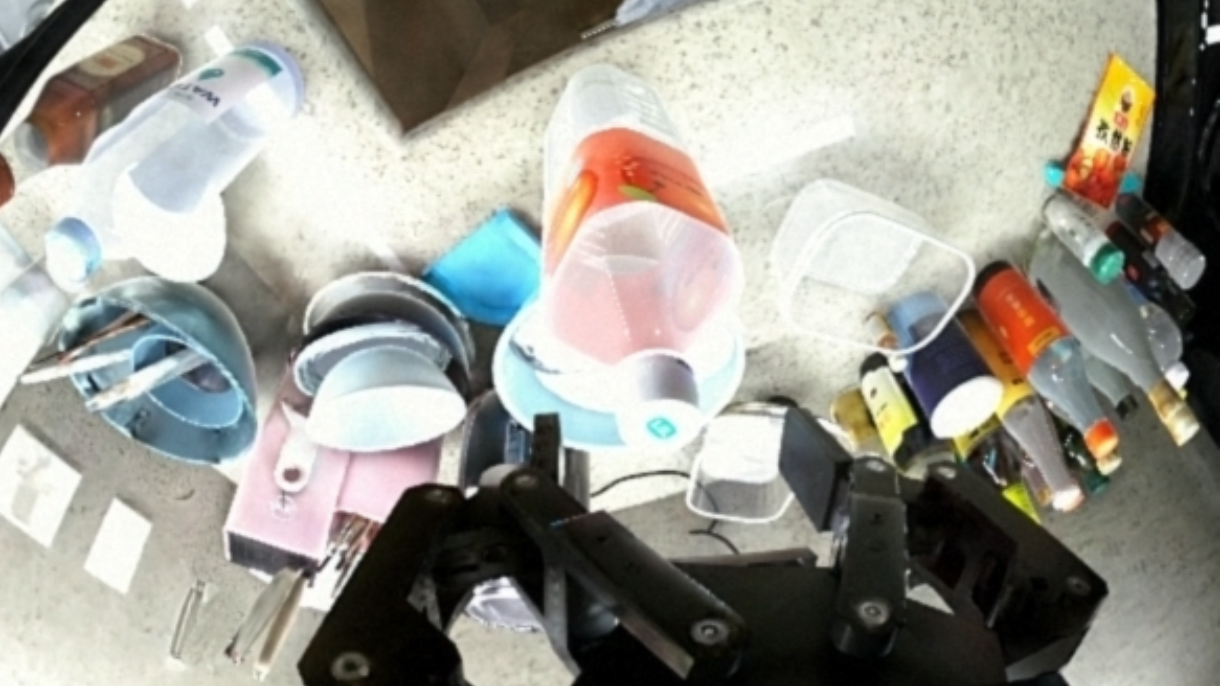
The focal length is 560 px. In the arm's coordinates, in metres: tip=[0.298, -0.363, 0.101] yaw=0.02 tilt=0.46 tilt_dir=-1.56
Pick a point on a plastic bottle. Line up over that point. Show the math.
Plastic bottle: pixel (628, 300)
Spot straight below the gripper: (652, 327)
Gap right in the image ≈ -0.008 m
Gap up in the image ≈ 0.006 m
Image right, in the arm's axes = (cos(yaw), sin(yaw)) = (cos(0.02), sin(0.02)) = (1.000, 0.020)
Image up, in the arm's axes = (-sin(yaw), cos(yaw)) = (-0.020, 1.000)
Move = gap right * image right + gap up * image up = -0.008 * (1.000, 0.020) + 0.006 * (-0.020, 1.000) = (-0.008, 0.006) m
Goal = tip + move = (0.298, -0.363) + (-0.008, 0.006) = (0.290, -0.357) m
Distance to move = sqrt((-0.008)^2 + 0.006^2) = 0.010 m
Already lined up (within 0.02 m)? 0.010 < 0.02, so yes
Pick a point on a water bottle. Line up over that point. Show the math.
Water bottle: pixel (254, 99)
Spot straight below the gripper: (652, 327)
Gap right in the image ≈ -0.240 m
Gap up in the image ≈ 0.048 m
Image right, in the arm's axes = (cos(yaw), sin(yaw)) = (cos(0.02), sin(0.02)) = (1.000, 0.020)
Image up, in the arm's axes = (-sin(yaw), cos(yaw)) = (-0.020, 1.000)
Move = gap right * image right + gap up * image up = -0.240 * (1.000, 0.020) + 0.048 * (-0.020, 1.000) = (-0.241, 0.043) m
Goal = tip + move = (0.298, -0.363) + (-0.241, 0.043) = (0.057, -0.320) m
Distance to move = sqrt((-0.241)^2 + 0.043^2) = 0.245 m
Already lined up (within 0.02 m)? 0.245 >= 0.02, so no
